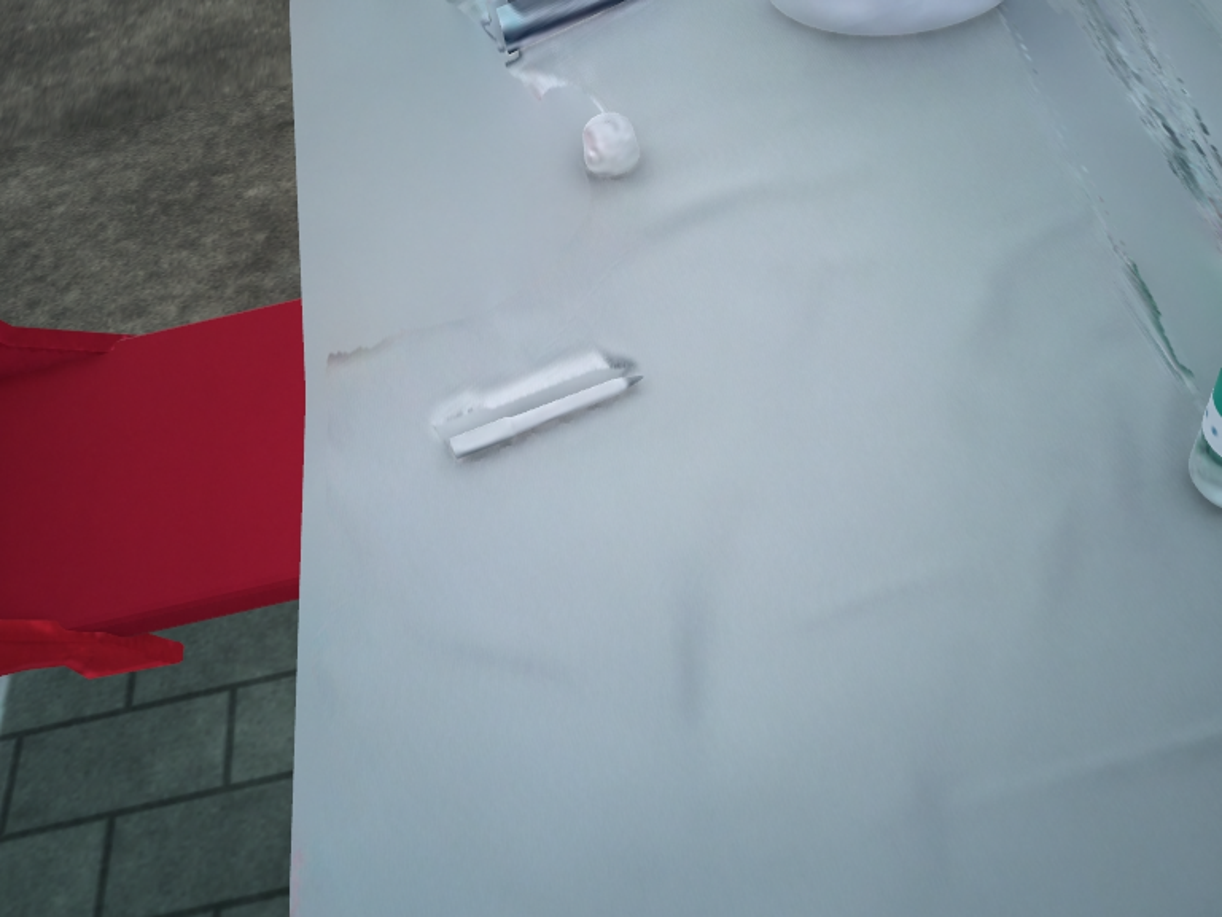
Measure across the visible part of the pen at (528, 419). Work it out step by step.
Actual size ≈ 13.9 cm
Edges: (451, 449), (642, 376)
Size in the image = sqrt((642 - 451)^2 + (449 - 376)^2) = 204 px
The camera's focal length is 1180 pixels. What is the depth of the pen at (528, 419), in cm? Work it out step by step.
Distance from the camera = focal length * actual size / size in the image = 1180 * 13.9 / 204 = 80.4 cm
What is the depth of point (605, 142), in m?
0.956
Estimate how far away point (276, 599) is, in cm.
104.7
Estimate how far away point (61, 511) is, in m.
1.132
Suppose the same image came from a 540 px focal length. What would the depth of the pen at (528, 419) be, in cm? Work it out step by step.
Distance from the camera = focal length * actual size / size in the image = 540 * 13.9 / 204 = 36.8 cm
